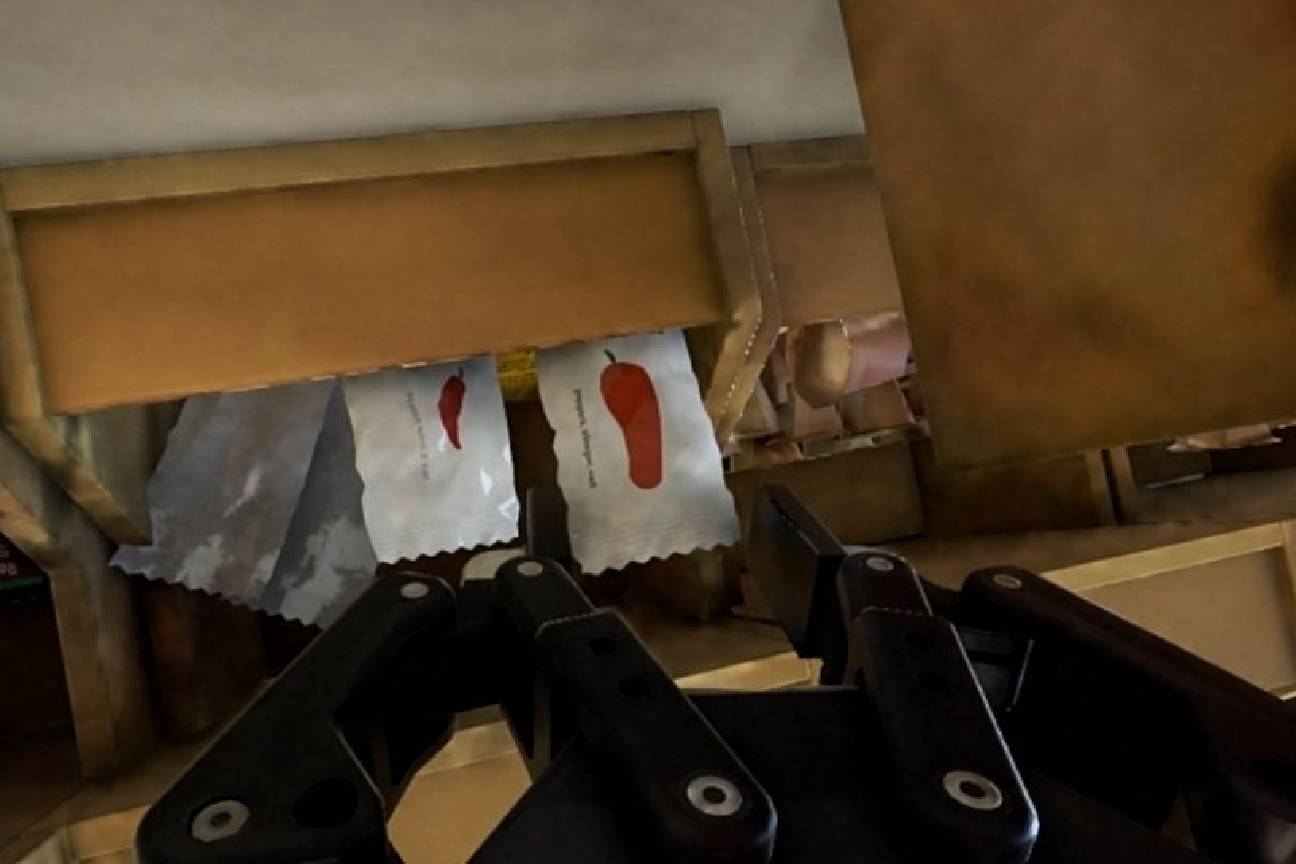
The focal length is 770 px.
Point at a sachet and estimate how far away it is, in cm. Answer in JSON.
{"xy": [413, 458], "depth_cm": 18.4}
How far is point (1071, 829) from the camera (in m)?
0.080
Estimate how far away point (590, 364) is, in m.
0.179
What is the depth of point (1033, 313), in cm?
11.2
